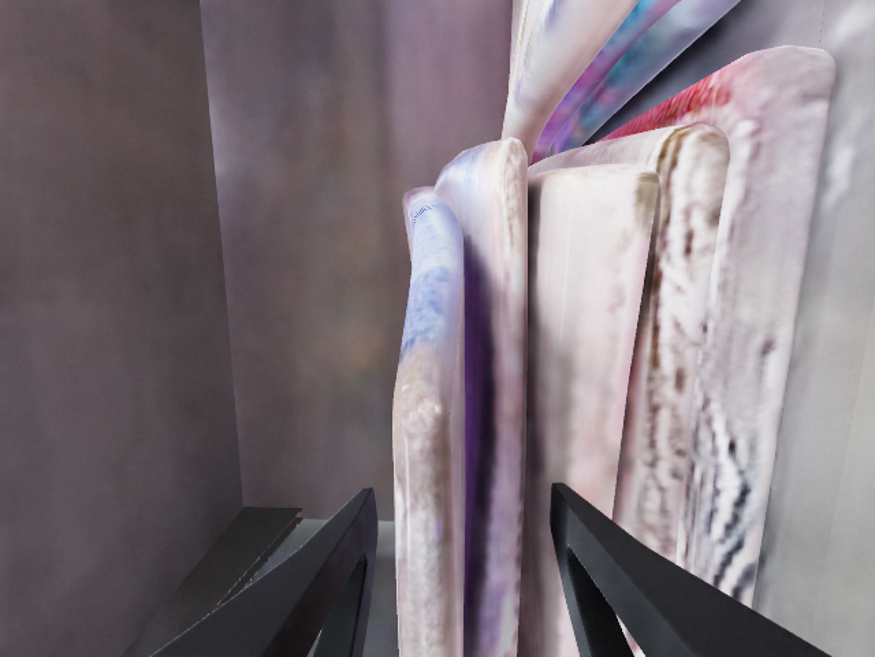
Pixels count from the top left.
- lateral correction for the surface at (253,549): 21 centimeters left
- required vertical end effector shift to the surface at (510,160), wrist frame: 9 centimeters up
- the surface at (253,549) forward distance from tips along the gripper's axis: 25 centimeters
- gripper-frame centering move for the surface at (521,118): 4 centimeters right and 11 centimeters up
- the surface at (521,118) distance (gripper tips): 20 centimeters
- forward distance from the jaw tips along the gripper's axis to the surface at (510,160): 5 centimeters
